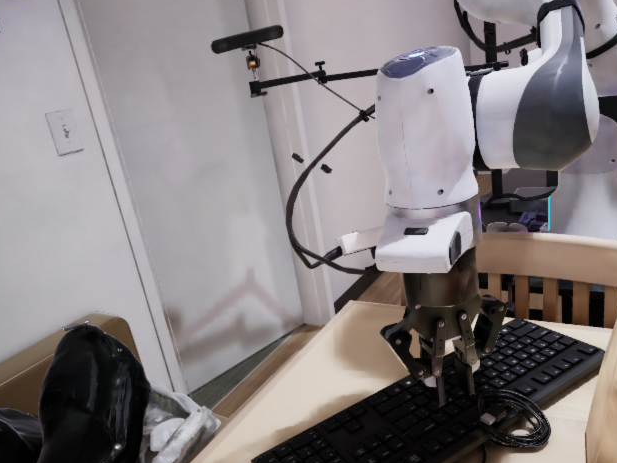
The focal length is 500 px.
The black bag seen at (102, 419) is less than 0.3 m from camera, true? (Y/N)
N
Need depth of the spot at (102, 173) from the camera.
about 1.35 m
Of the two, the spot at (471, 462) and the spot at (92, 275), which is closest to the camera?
the spot at (471, 462)
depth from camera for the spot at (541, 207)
about 1.29 m
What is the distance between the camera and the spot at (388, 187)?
about 0.47 m
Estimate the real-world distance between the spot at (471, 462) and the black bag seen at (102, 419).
about 0.46 m
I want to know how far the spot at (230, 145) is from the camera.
about 2.07 m
